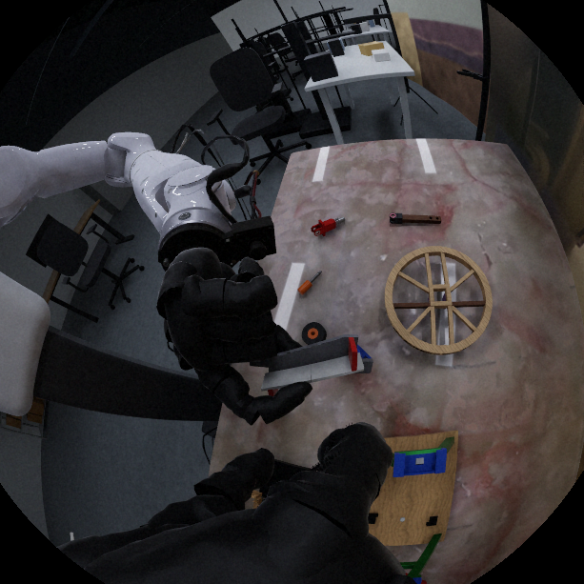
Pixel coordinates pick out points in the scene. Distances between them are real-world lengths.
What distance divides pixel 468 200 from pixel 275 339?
488 mm

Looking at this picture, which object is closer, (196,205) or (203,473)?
(196,205)

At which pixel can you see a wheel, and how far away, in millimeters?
[391,281], 351 millimeters

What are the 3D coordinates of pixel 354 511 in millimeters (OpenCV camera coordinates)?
(14, 48, 36)

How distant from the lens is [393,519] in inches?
8.32

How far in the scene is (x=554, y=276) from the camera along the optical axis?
249 millimetres

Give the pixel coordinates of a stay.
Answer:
(436, 220)

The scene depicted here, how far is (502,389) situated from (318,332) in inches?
12.64

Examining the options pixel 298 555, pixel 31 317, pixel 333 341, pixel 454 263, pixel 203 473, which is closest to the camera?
pixel 298 555

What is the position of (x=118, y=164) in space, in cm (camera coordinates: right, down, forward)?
(-34.4, -25.3, 34.0)

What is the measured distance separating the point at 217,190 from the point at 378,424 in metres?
0.383

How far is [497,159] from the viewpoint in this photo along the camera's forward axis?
38.6 centimetres

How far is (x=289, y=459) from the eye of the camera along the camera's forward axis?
324mm

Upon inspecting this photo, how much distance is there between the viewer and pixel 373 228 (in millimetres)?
448

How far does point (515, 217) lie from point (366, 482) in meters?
0.559

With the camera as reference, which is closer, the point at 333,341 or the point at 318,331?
the point at 333,341

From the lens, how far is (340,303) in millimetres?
411

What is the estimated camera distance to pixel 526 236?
11.87 inches

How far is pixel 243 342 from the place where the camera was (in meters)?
0.153
